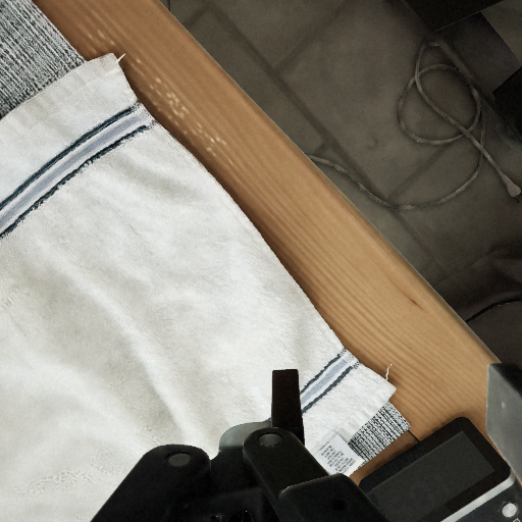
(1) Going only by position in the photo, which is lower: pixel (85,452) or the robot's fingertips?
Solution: pixel (85,452)
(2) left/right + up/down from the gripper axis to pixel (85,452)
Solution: 169 millimetres left, 145 millimetres down
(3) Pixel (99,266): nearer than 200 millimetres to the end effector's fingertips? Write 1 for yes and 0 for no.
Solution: 0
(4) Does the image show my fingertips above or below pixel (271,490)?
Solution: above
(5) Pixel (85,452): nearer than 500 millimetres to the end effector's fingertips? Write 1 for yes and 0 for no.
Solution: 1
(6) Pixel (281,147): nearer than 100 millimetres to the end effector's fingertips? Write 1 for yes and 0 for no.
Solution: 0
